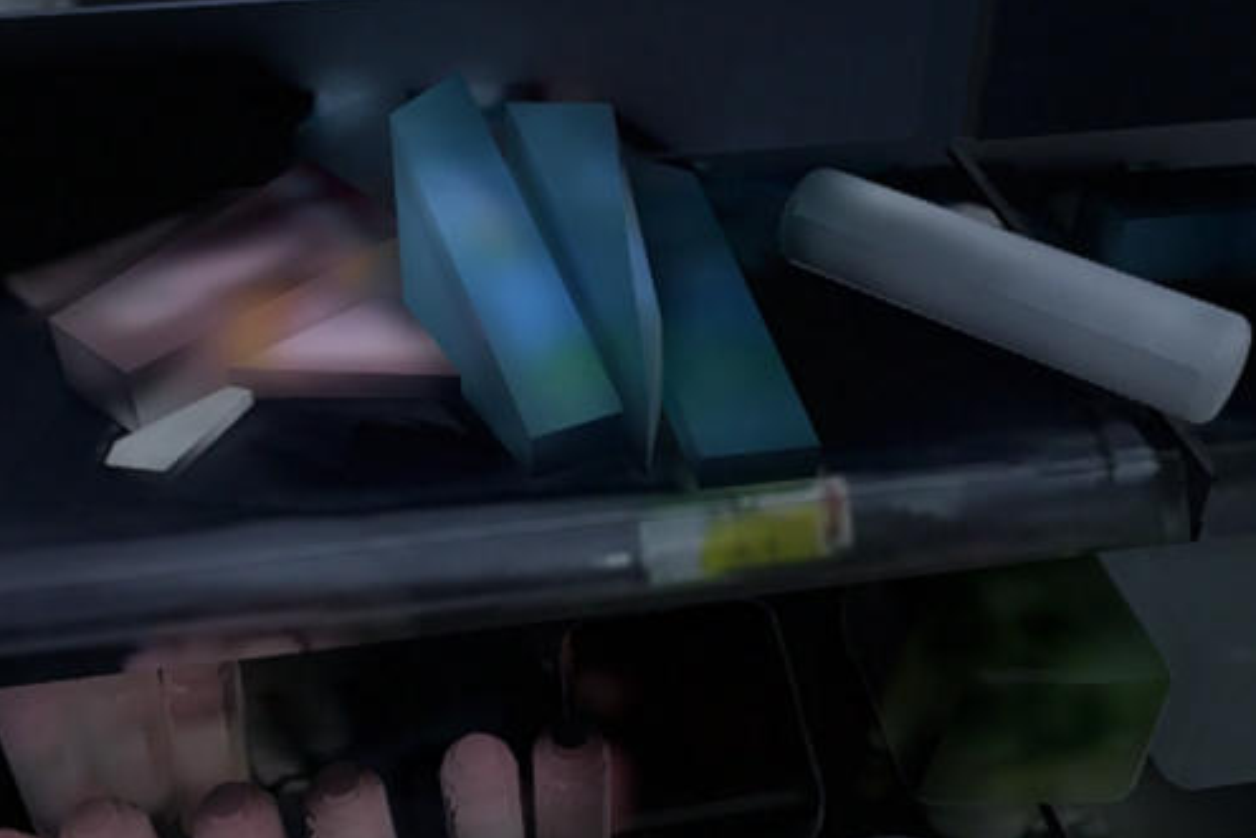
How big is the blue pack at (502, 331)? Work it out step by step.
Real size: about 18.1 cm
Edge pixels: (396, 111), (568, 468)
Apparent size = sqrt((568 - 396)^2 + (468 - 111)^2) = 396 px
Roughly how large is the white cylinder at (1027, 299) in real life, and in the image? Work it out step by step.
Real size: about 22.4 cm
Edge pixels: (785, 212), (1238, 376)
Apparent size = sqrt((1238 - 785)^2 + (376 - 212)^2) = 482 px
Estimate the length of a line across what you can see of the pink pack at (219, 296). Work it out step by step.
Real size: about 17.2 cm
Edge pixels: (63, 373), (390, 212)
Apparent size = sqrt((390 - 63)^2 + (373 - 212)^2) = 364 px
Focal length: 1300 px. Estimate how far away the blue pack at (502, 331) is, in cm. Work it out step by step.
Depth = focal length * real size / apparent size = 1300 * 18.1 / 396 = 59.4 cm
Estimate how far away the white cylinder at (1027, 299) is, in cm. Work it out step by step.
Depth = focal length * real size / apparent size = 1300 * 22.4 / 482 = 60.4 cm
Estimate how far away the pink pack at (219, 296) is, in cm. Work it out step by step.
Depth = focal length * real size / apparent size = 1300 * 17.2 / 364 = 61.4 cm
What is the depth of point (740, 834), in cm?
70.9
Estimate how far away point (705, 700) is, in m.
0.760
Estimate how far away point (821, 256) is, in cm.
66.6
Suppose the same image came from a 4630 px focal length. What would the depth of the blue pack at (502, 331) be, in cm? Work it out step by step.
Depth = focal length * real size / apparent size = 4630 * 18.1 / 396 = 211.6 cm
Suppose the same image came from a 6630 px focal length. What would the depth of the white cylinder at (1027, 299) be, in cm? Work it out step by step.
Depth = focal length * real size / apparent size = 6630 * 22.4 / 482 = 308.1 cm
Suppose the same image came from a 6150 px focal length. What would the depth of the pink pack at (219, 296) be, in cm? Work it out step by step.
Depth = focal length * real size / apparent size = 6150 * 17.2 / 364 = 290.6 cm
